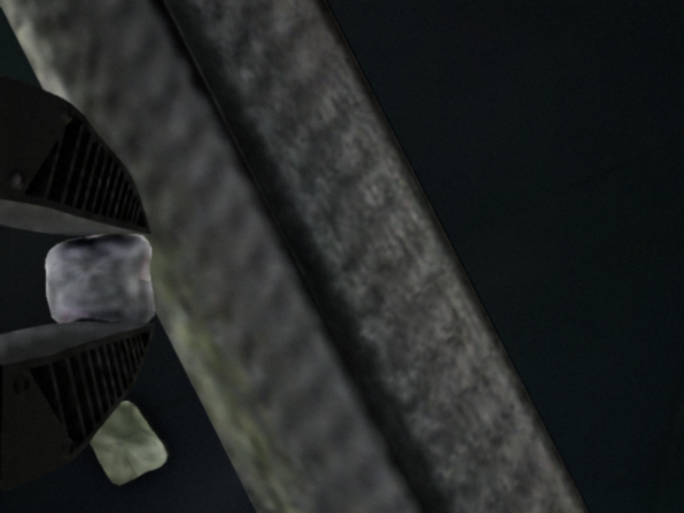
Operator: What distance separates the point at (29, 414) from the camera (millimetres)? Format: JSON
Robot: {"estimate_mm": 129}
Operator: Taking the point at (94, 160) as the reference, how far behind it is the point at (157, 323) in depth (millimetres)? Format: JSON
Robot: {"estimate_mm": 91}
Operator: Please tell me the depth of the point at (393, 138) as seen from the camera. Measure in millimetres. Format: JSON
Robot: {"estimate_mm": 239}
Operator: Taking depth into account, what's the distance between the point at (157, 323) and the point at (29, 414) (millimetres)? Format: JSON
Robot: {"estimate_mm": 117}
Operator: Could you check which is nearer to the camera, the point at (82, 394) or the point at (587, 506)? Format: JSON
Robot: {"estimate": "point at (82, 394)"}
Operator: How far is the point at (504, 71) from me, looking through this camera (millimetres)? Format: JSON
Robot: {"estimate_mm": 241}
